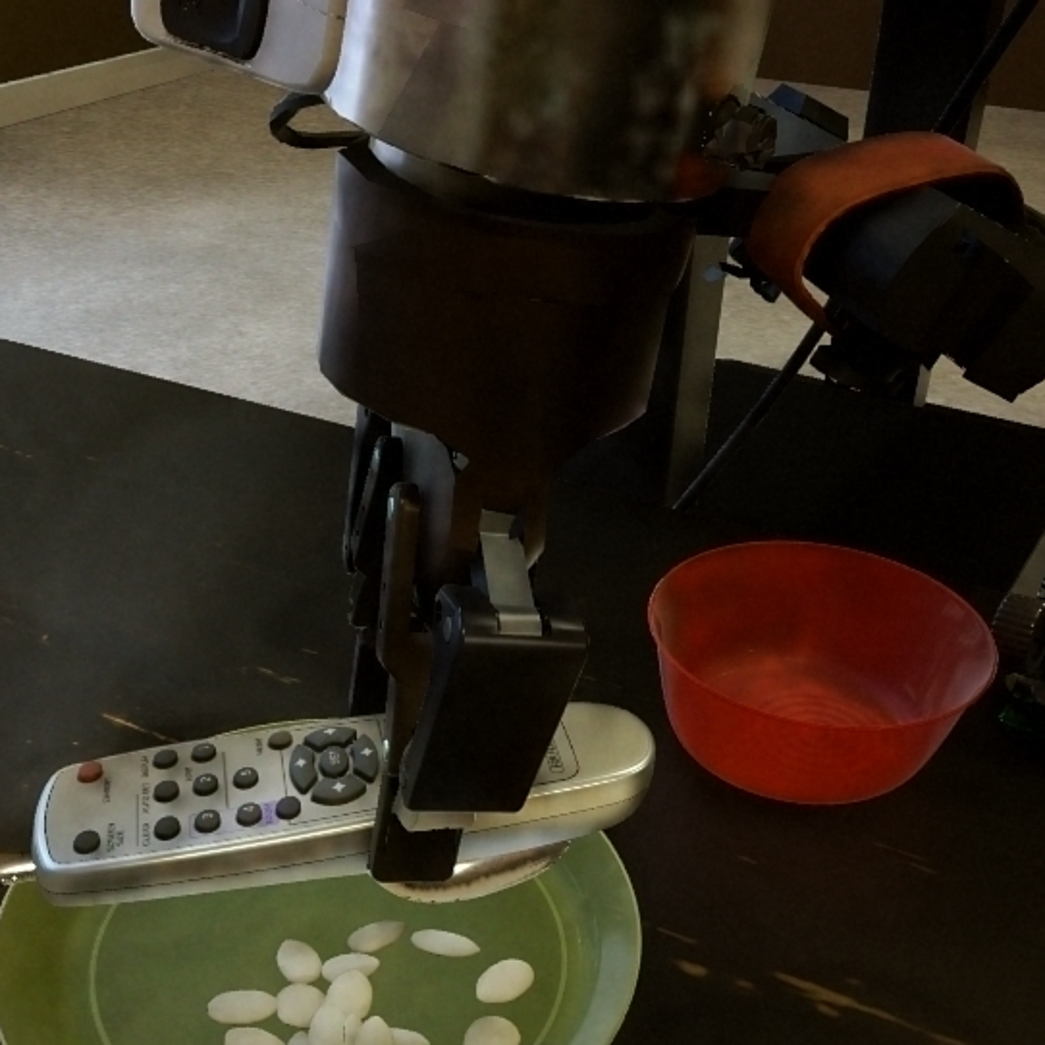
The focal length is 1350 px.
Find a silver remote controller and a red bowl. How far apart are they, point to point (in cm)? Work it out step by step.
Silver remote controller: pixel (324, 803), depth ≈ 34.9 cm
Red bowl: pixel (837, 635), depth ≈ 53.2 cm
Offset in the image plane ≈ 18.9 cm
Depth offset = 53.2 − 34.9 = 18.3 cm
Total distance = √(offset in the image plane² + depth offset²) = √(18.9² + 18.3²) = 26.3 cm
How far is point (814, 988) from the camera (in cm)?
40.0
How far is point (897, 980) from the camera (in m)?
0.403
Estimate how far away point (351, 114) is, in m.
0.252
